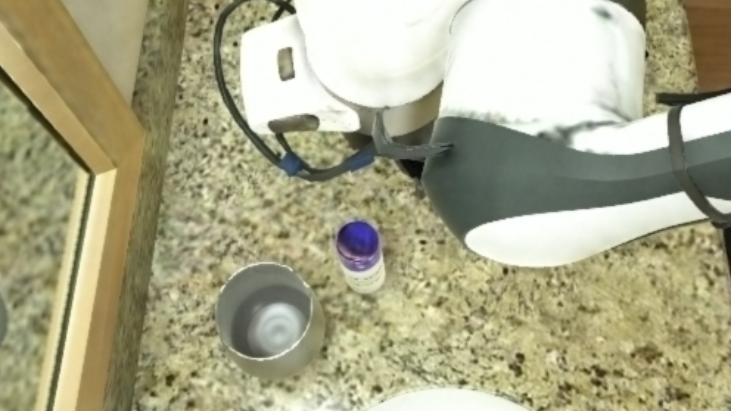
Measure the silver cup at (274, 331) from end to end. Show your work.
Actual size ≈ 10.3 cm
Edge pixels: (243, 267), (296, 374)
Apparent size = √((296 − 243)² + (374 − 267)²) = 119 px
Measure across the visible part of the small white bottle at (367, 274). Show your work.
Actual size ≈ 3.6 cm
Edge pixels: (346, 279), (384, 271)
Apparent size = √((384 − 346)² + (279 − 271)²) = 39 px
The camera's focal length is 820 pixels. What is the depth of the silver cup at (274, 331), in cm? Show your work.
Distance = focal length × actual size ÷ apparent size = 820 × 10.3 ÷ 119 = 71.0 cm
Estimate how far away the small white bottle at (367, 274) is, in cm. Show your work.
Distance = focal length × actual size ÷ apparent size = 820 × 3.6 ÷ 39 = 75.7 cm
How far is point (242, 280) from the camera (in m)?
0.690
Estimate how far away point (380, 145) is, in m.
0.381
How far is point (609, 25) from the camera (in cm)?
36.9
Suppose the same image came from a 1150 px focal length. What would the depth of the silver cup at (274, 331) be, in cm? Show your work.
Distance = focal length × actual size ÷ apparent size = 1150 × 10.3 ÷ 119 = 99.5 cm
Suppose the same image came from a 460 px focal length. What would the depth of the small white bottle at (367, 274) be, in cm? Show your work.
Distance = focal length × actual size ÷ apparent size = 460 × 3.6 ÷ 39 = 42.5 cm
